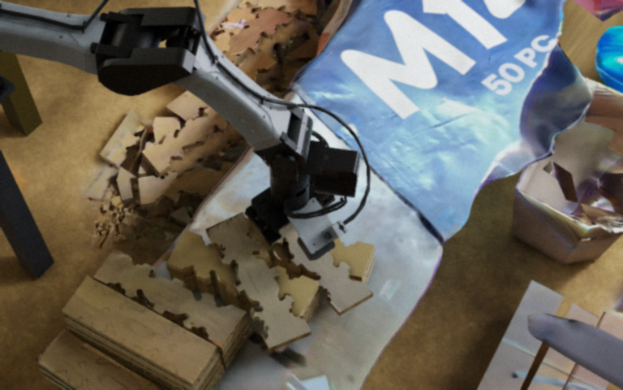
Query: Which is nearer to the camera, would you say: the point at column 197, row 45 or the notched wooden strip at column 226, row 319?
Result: The point at column 197, row 45.
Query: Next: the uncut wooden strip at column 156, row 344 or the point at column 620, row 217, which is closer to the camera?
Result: The uncut wooden strip at column 156, row 344.
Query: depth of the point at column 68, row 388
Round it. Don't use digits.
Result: One hundred sixty centimetres.
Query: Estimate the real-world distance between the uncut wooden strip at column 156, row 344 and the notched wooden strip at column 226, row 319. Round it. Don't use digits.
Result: Eleven centimetres.
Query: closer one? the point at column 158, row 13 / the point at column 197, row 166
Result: The point at column 158, row 13.
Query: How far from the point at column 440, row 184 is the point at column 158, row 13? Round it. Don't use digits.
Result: Sixty-six centimetres.
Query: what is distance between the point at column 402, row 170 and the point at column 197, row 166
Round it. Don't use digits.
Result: Forty-four centimetres.
